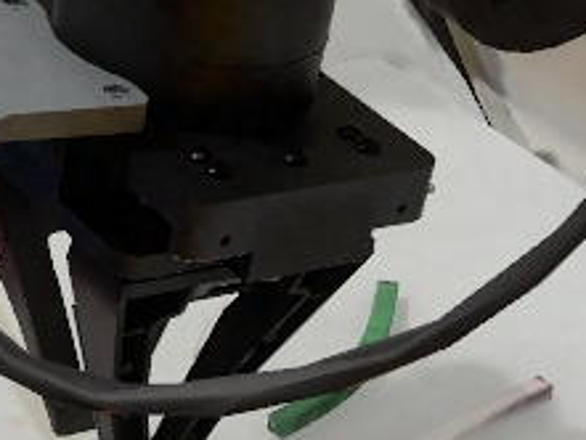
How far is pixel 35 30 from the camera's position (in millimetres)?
478

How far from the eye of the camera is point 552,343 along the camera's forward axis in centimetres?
62.8

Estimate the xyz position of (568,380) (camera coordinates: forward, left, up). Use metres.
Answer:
(0.614, -0.073, -0.042)

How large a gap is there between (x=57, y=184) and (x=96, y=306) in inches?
1.03

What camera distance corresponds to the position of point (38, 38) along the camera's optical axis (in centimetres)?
47.5

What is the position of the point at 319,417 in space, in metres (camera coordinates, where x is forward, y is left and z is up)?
(0.592, -0.007, -0.050)

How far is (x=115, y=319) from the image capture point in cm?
47.4

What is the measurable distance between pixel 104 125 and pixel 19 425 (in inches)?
7.31

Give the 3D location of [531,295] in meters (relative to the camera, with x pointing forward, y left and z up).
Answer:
(0.647, -0.066, -0.021)

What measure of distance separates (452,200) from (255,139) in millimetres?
218

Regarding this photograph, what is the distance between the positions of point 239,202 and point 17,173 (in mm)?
62

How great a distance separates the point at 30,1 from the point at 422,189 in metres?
0.091

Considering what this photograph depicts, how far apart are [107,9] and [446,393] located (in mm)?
182

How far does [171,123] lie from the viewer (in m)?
0.471

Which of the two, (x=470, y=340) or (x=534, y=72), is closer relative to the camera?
(x=470, y=340)

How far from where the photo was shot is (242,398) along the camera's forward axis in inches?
15.51

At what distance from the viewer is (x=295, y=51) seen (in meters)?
0.474

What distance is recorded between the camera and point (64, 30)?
0.478 m

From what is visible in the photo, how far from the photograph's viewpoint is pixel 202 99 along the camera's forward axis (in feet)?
1.538
